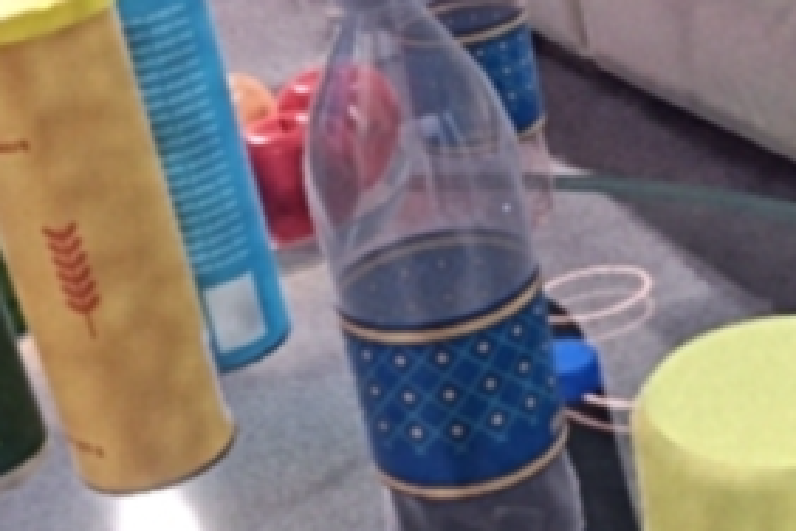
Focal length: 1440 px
* **required jaw opening for the yellow chips can at <83, 266>:** 6.7 centimetres
* **deeper object, the yellow chips can at <83, 266> vs the clear bottle at <433, 173>:** The yellow chips can
